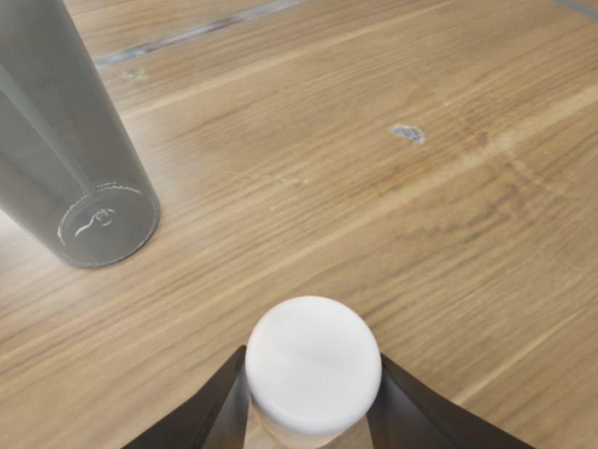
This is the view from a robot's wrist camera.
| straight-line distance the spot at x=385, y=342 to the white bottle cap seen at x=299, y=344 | 11.5 centimeters. |
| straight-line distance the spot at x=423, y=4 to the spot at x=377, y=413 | 41.6 centimeters. |
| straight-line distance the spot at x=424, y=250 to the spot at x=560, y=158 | 13.3 centimeters. |
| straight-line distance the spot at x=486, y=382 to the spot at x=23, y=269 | 25.9 centimeters. |
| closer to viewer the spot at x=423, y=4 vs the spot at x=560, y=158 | The spot at x=560, y=158. |
